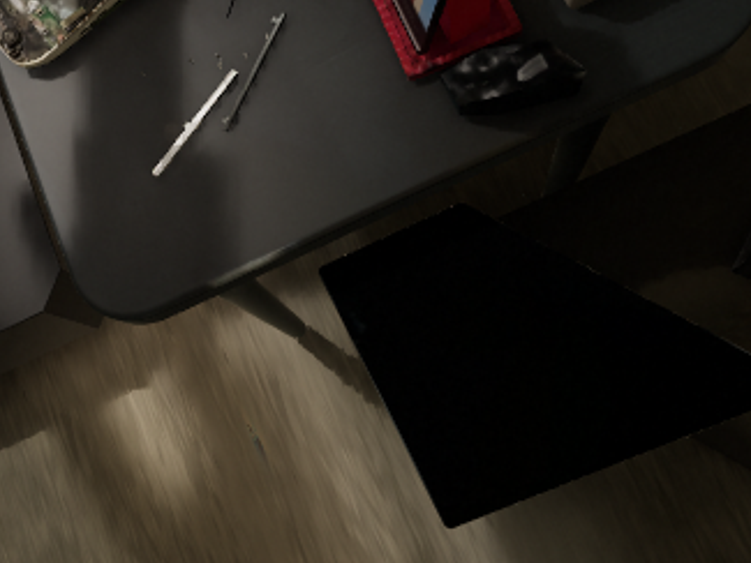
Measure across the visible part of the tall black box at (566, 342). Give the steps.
Actual span ≈ 25.4 cm
Endpoints: (523, 233), (614, 463)
Span in the image = √((614 - 523)² + (463 - 233)²) = 247 px
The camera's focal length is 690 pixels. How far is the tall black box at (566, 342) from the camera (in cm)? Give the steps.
Distance from the camera = focal length × actual span / span in the image = 690 × 25.4 / 247 = 71.0 cm
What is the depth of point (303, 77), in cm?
74.1
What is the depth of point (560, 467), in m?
0.702
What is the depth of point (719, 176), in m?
0.817
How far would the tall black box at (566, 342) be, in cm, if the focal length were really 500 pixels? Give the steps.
Distance from the camera = focal length × actual span / span in the image = 500 × 25.4 / 247 = 51.4 cm
